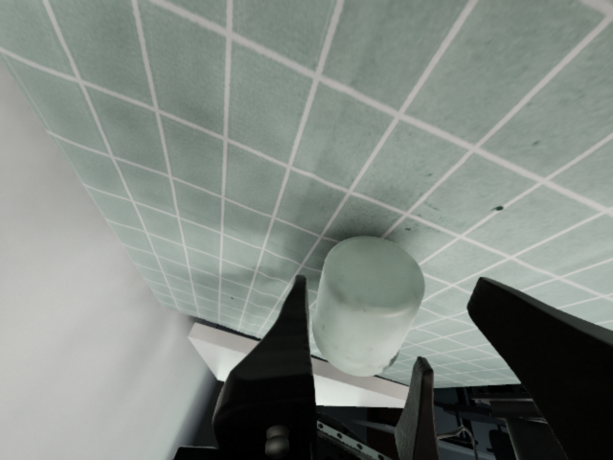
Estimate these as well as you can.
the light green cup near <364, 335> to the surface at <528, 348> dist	7 cm
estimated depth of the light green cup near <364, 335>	12 cm
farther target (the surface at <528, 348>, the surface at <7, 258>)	the surface at <7, 258>
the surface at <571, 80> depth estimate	8 cm
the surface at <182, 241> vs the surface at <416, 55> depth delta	14 cm
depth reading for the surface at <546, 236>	13 cm
